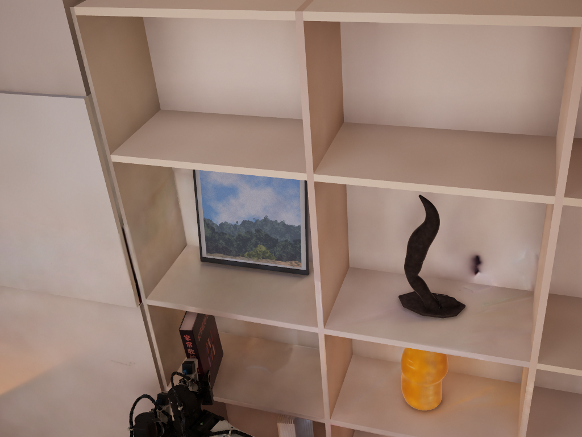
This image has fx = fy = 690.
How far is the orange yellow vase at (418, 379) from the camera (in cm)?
185.6
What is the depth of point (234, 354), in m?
2.22
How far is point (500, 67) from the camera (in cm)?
154.9
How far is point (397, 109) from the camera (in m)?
1.68
